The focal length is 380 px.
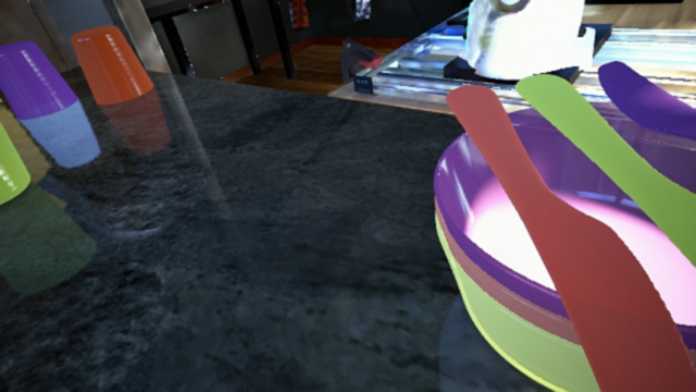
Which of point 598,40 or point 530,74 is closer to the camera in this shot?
point 530,74

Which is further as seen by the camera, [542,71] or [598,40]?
[598,40]

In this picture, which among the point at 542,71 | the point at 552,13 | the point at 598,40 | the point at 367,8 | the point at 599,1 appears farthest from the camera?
the point at 599,1

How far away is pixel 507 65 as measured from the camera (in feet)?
1.686

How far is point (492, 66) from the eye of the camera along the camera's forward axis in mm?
528

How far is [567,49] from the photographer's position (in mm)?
496

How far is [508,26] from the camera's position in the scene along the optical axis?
0.492 meters

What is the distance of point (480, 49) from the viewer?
0.539 m

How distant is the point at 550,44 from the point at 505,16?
69 mm

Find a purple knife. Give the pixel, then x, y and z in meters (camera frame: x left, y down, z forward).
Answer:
(678, 115), at (-0.123, -0.030, 0.141)

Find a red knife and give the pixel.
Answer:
(611, 328)

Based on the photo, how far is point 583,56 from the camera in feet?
1.720

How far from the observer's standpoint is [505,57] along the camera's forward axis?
511mm

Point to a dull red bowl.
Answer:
(537,316)

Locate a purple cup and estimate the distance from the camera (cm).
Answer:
[25,84], 48.7 cm

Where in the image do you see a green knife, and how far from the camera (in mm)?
(611, 159), 122 mm

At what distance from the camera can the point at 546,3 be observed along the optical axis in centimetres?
46.8

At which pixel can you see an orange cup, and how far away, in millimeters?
(114,61), 485 millimeters

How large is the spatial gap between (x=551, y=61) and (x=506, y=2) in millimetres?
99

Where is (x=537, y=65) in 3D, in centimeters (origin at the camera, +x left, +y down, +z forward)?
(-25.1, -17.2, 50.3)

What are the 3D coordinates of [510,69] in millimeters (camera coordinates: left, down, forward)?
(-220, -171, 513)

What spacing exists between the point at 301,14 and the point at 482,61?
0.427 m
